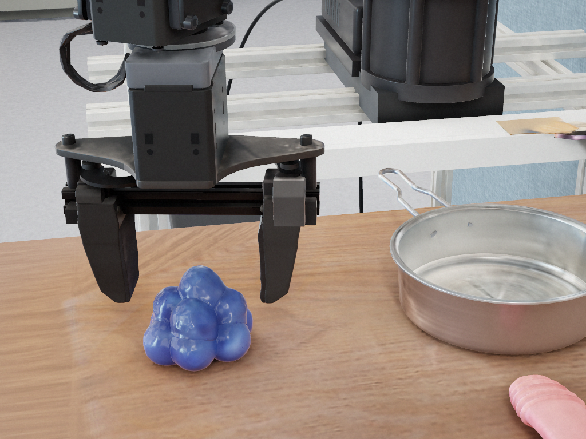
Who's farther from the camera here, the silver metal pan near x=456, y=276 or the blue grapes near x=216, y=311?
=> the silver metal pan
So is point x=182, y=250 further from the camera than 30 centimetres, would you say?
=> yes
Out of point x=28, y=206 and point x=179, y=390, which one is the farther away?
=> point x=28, y=206
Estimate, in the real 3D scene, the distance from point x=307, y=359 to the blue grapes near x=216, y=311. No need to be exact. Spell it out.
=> four centimetres
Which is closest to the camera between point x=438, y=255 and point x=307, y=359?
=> point x=307, y=359
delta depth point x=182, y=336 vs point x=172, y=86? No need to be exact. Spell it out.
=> six centimetres
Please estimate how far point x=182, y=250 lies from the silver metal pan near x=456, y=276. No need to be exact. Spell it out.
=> fourteen centimetres
